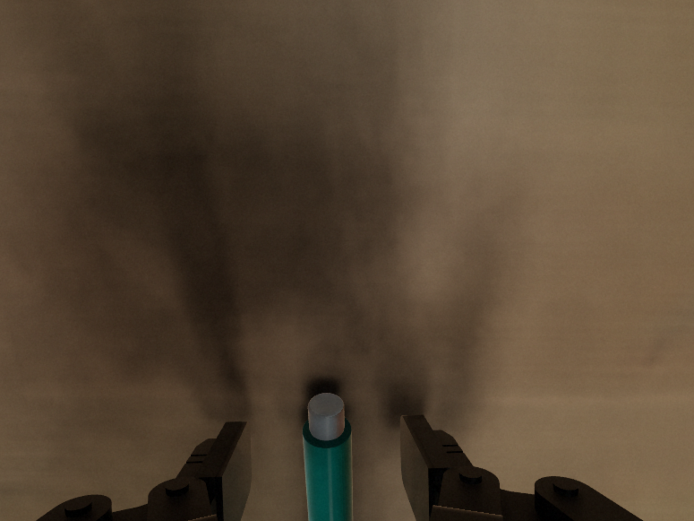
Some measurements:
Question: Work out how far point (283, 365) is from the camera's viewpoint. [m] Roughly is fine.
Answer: 0.15

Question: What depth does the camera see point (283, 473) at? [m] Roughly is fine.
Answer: 0.17

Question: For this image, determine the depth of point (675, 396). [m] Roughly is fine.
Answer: 0.16

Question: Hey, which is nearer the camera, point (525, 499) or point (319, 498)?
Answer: point (525, 499)

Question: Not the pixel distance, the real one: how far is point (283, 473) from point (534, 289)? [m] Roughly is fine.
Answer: 0.11

